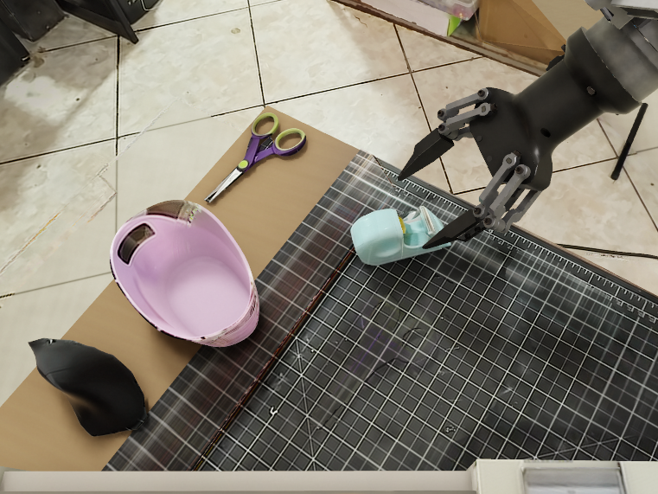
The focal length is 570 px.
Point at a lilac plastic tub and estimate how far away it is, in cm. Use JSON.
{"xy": [211, 299], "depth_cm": 55.1}
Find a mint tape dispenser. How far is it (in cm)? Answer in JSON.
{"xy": [410, 235], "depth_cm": 53.0}
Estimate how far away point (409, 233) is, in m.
0.553
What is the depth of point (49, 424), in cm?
50.9
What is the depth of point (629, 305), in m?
0.517
